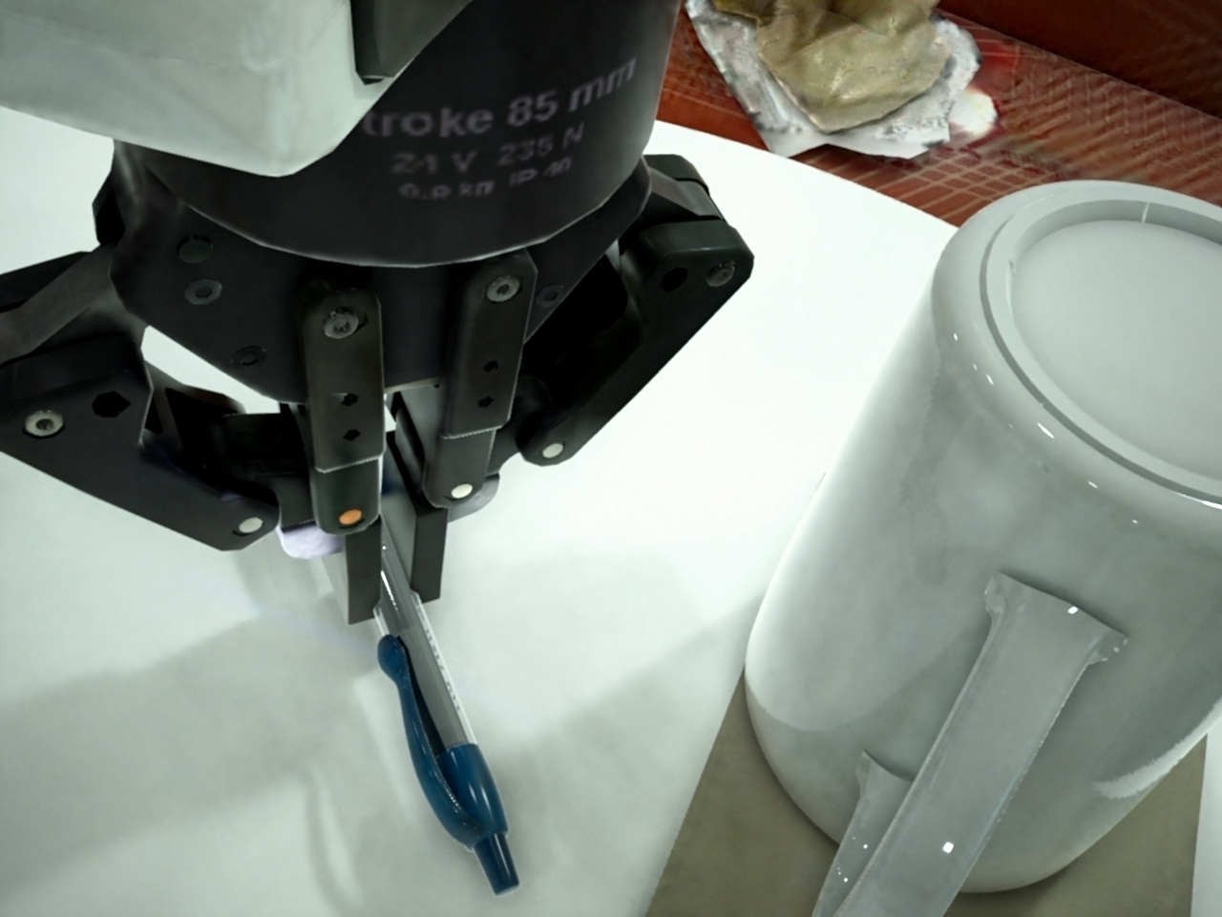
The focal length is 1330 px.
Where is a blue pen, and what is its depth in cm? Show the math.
Pixel: (442, 753)
Edges: (380, 598), (504, 895)
Size in the image = √((504 - 380)² + (895 - 598)²) = 322 px
Real size ≈ 6.6 cm
Distance = focal length × real size / size in the image = 1330 × 6.6 / 322 = 27.3 cm
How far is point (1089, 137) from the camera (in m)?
0.961
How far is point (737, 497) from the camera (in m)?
0.339
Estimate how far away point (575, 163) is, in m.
0.166
